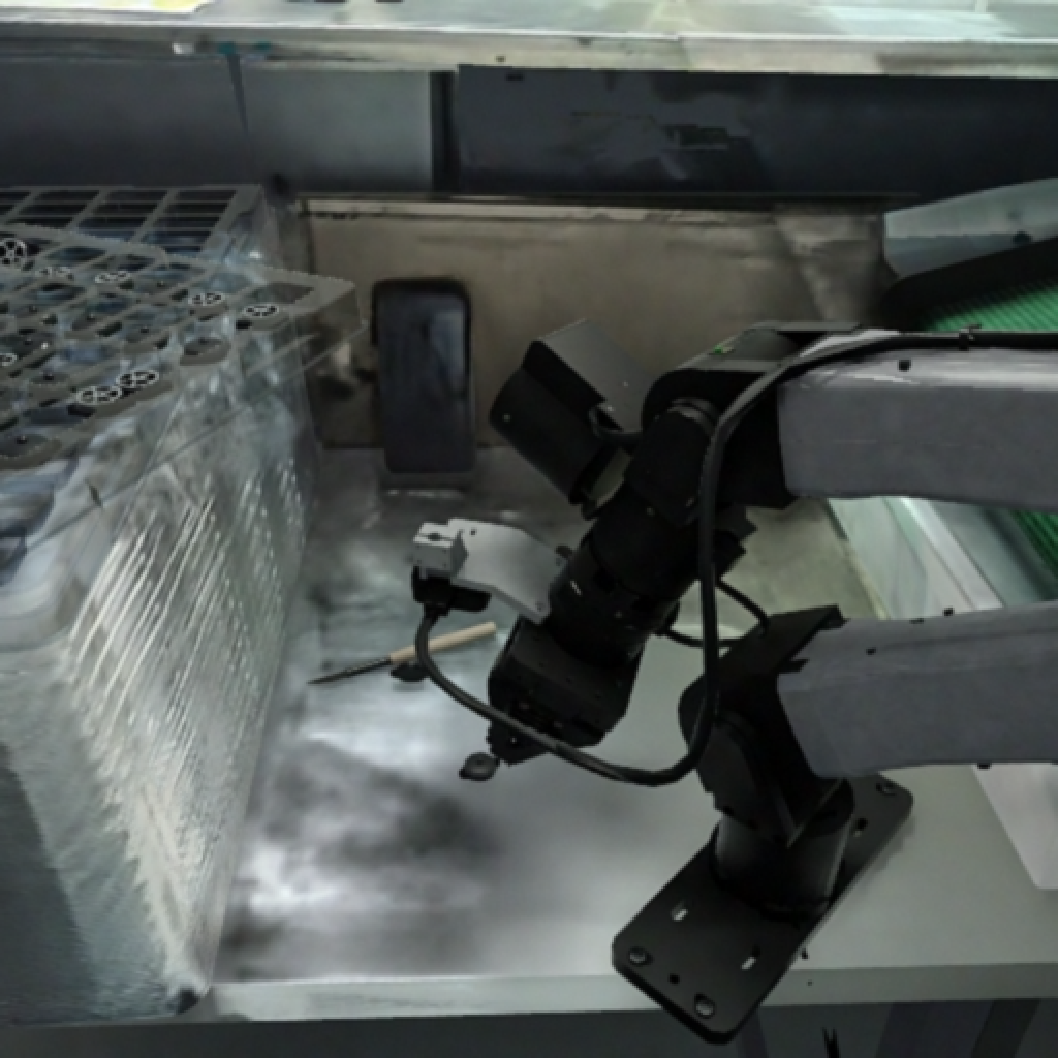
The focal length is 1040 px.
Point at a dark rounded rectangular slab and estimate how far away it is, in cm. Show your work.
Position in the image: (439, 339)
Opposite edges: (421, 274), (430, 473)
Apparent size = sqrt((430 - 421)**2 + (473 - 274)**2) = 199 px
Real size ~ 17.0 cm
Depth = focal length * real size / apparent size = 1040 * 17.0 / 199 = 88.8 cm
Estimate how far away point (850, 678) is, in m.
0.433
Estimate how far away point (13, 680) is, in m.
0.373
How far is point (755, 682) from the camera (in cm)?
46.1
